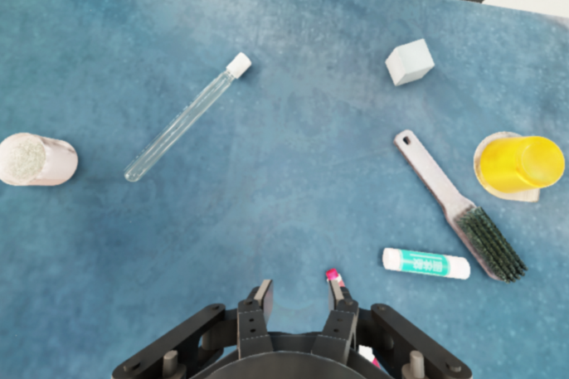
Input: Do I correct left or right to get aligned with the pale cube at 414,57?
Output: Right
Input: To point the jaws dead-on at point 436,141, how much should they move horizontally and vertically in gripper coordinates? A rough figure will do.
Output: Right: 17 centimeters, up: 14 centimeters
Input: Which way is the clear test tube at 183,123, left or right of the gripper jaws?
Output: Left
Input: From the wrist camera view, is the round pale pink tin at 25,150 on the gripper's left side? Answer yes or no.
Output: Yes
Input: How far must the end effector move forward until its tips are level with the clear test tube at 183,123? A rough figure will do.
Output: 10 centimeters
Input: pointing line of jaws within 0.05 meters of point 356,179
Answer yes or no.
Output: No
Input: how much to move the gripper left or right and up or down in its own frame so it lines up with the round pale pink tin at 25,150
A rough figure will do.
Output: Left: 31 centimeters, up: 12 centimeters
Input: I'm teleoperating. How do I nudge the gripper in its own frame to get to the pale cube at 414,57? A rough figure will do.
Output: Right: 13 centimeters, up: 24 centimeters, forward: 8 centimeters
